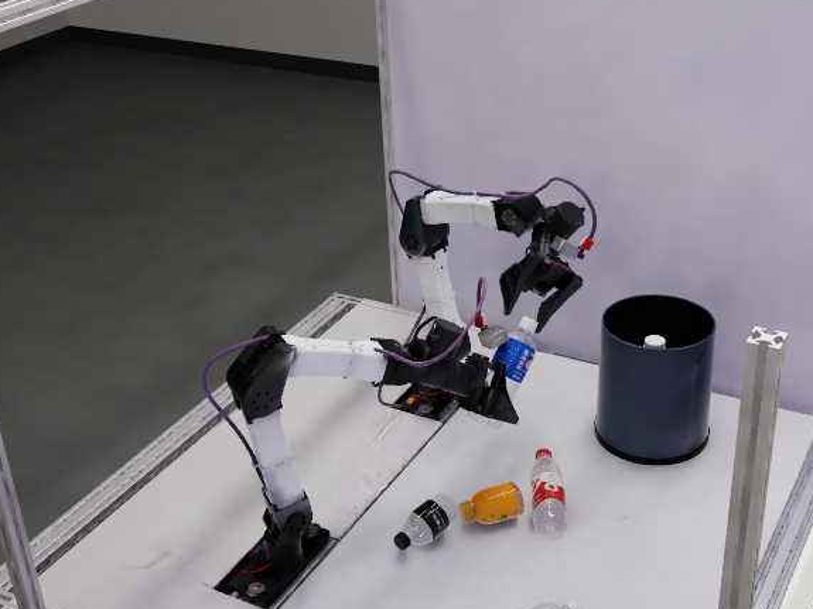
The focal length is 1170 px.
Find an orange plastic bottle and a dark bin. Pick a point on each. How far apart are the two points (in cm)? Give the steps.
Orange plastic bottle: pixel (488, 509), depth: about 213.0 cm
Dark bin: pixel (672, 390), depth: about 223.0 cm
Gap in the image plane: about 40.9 cm
Depth gap = 223.0 - 213.0 = 10.0 cm
Total distance = sqrt(gap in the image plane^2 + depth gap^2) = sqrt(40.9^2 + 10.0^2) = 42.1 cm
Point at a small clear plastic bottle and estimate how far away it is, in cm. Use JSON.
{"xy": [441, 507], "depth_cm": 211.1}
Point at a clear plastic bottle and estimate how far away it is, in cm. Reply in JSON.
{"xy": [552, 498], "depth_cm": 212.7}
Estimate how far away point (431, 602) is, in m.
1.99
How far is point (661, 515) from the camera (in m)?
2.18
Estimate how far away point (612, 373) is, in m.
2.27
